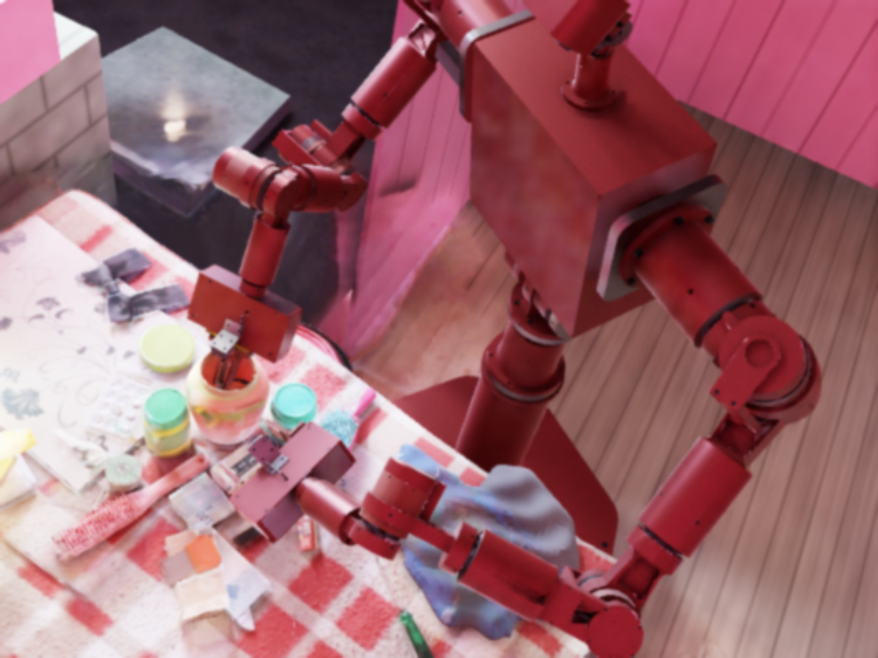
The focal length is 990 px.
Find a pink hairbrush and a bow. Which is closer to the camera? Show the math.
Pink hairbrush: pixel (115, 521), depth ≈ 134.4 cm
Bow: pixel (104, 274), depth ≈ 158.9 cm
Compare the depths: 134.4 < 158.9
Answer: pink hairbrush
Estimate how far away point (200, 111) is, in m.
2.906
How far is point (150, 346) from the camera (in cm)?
151.7
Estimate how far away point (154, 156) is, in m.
2.760
